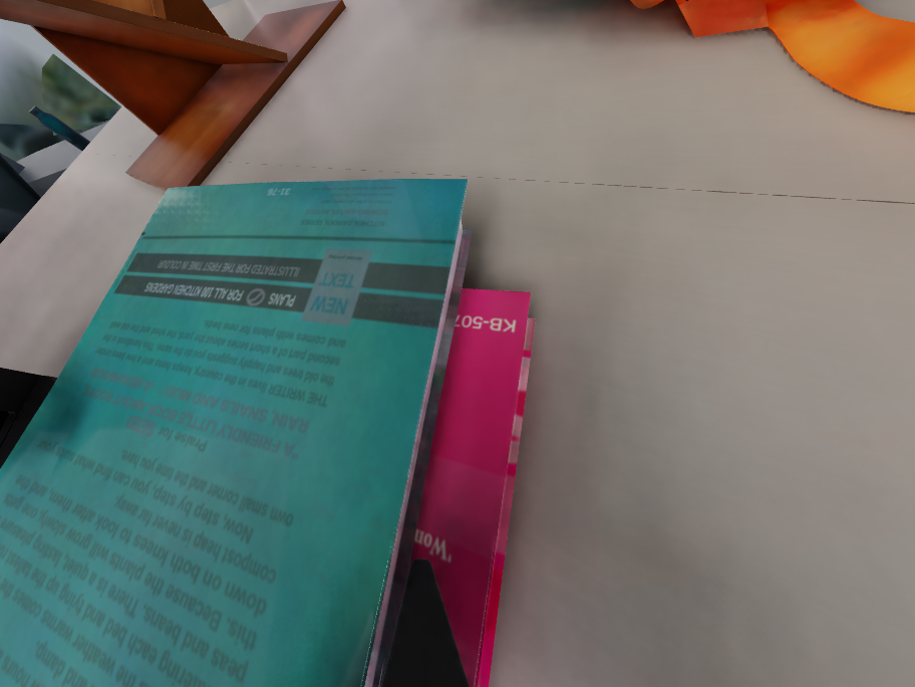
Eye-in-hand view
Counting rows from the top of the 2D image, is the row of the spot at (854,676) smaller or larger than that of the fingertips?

Larger

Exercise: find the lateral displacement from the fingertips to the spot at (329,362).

Left 3.0 centimetres

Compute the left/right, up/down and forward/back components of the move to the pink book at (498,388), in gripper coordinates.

Right 2.9 centimetres; up 3.2 centimetres; forward 4.3 centimetres

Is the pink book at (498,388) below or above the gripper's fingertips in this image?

Above

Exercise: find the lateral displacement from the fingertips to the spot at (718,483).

Right 10.1 centimetres

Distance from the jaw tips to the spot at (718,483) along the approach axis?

About 2.3 centimetres

